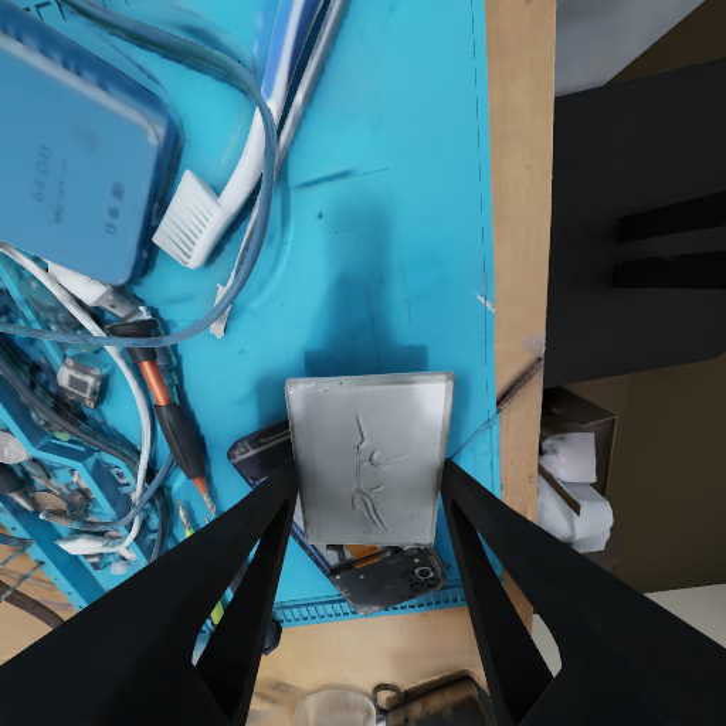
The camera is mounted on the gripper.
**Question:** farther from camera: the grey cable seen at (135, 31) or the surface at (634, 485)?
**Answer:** surface at (634, 485)

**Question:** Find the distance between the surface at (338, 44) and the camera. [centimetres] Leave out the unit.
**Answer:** 8.8

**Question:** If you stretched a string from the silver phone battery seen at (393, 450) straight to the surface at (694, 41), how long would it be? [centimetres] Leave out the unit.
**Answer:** 128.4

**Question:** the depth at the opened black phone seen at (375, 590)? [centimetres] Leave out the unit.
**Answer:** 16.6

